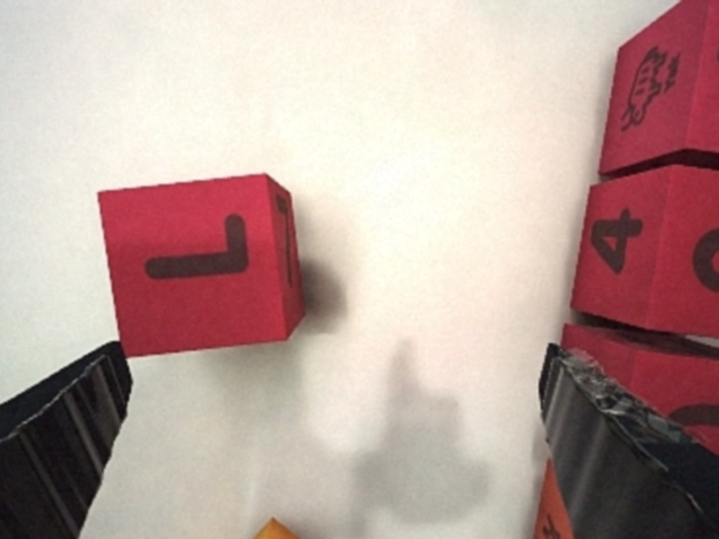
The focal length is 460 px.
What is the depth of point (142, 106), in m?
0.180
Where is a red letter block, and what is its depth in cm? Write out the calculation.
Pixel: (185, 283)
Edge pixels: (109, 275), (297, 253)
Span in the image = √((297 - 109)² + (275 - 253)²) = 189 px
True span ≈ 6.1 cm
Depth = focal length · true span / span in the image = 460 · 6.1 / 189 = 14.8 cm
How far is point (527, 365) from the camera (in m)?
0.190
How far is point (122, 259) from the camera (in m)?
0.135
